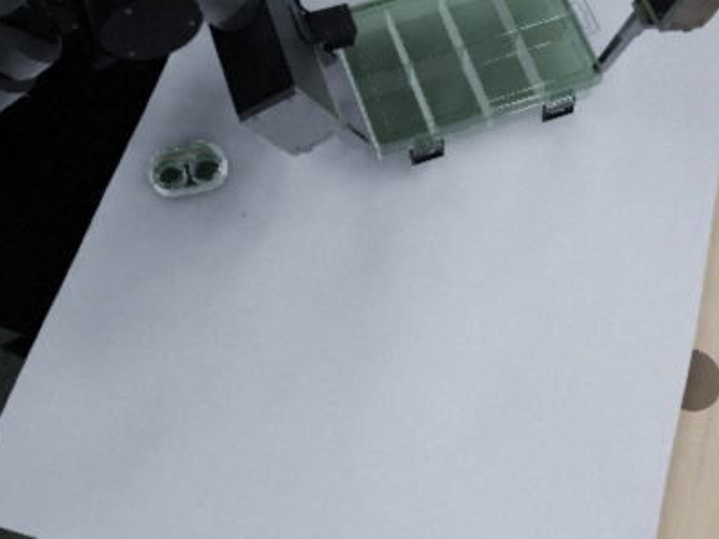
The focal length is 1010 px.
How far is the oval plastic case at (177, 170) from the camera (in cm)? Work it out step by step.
Actual size ≈ 6.4 cm
Endpoints: (148, 176), (227, 162)
Size in the image = √((227 − 148)² + (176 − 162)²) = 80 px
Depth = focal length × actual size ÷ size in the image = 1010 × 6.4 ÷ 80 = 80.8 cm
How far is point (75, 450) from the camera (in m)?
0.745
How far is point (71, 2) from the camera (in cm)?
53.6
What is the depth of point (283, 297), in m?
0.801
